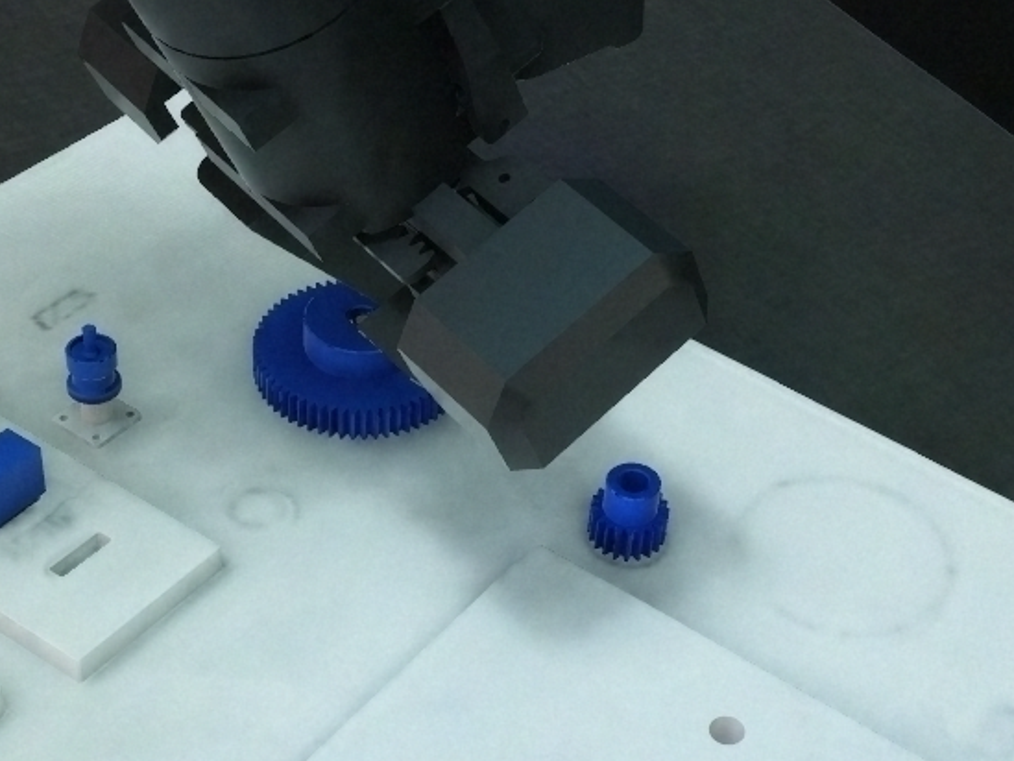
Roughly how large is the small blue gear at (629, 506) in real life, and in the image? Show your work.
Real size ≈ 2.6 cm
Edge pixels: (622, 557), (636, 463)
Size in the image = √((636 − 622)² + (557 − 463)²) = 95 px
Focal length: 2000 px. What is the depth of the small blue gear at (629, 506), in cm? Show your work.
Depth = focal length × real size ÷ size in the image = 2000 × 2.6 ÷ 95 = 54.7 cm
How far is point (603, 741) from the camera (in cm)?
48.6
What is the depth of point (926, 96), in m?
0.765
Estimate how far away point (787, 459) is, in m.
0.593
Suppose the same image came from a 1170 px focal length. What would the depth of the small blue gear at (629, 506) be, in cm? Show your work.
Depth = focal length × real size ÷ size in the image = 1170 × 2.6 ÷ 95 = 32.0 cm
